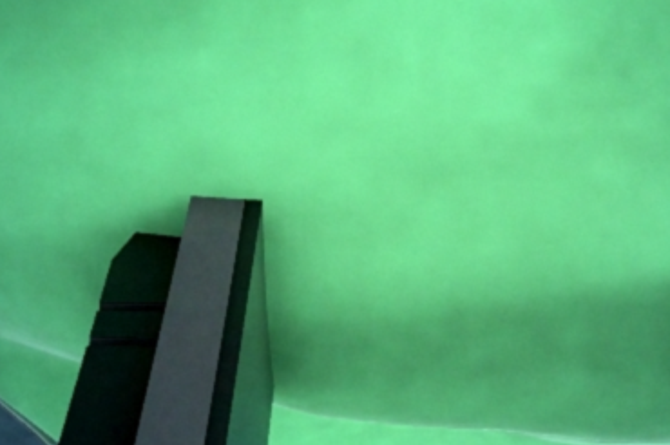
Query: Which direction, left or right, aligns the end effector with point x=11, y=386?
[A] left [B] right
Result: A
